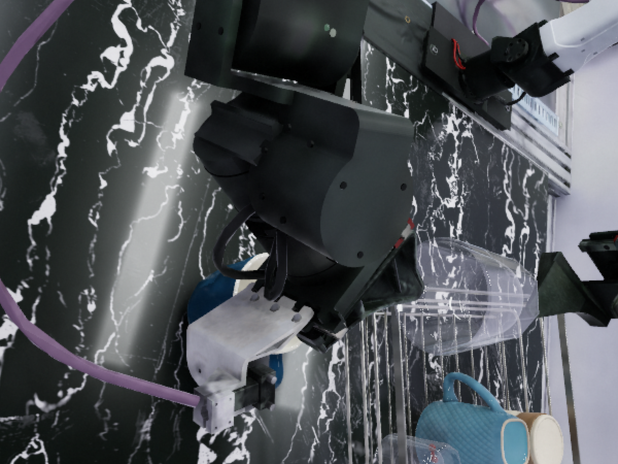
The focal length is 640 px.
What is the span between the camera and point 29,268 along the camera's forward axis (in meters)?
0.525

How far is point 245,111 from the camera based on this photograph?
32.9cm

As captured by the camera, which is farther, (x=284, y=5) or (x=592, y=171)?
(x=592, y=171)

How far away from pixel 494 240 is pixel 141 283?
53.9 cm

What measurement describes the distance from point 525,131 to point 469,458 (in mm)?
589

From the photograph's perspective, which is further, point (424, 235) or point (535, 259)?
point (535, 259)

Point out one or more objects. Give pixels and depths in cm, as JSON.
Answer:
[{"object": "light blue cup", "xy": [506, 445], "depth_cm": 64.1}, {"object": "large clear cup", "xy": [452, 296], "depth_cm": 51.4}, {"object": "silver wire dish rack", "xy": [401, 427], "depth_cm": 58.2}]

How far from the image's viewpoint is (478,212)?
2.972 feet

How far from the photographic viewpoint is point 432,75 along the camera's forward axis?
87.8 centimetres

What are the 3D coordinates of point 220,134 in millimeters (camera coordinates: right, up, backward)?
(-45, 50, -339)

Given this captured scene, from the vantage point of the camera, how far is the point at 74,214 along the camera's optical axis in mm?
553

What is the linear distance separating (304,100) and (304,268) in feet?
0.385

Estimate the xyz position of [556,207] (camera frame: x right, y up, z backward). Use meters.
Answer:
(0.444, 0.043, -1.109)

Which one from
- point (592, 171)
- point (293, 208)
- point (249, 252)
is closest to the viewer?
point (293, 208)

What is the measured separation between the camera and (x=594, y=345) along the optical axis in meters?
0.960

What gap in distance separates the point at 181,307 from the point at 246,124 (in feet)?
1.008

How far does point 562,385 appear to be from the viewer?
0.980 m

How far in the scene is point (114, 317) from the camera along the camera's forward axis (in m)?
0.559
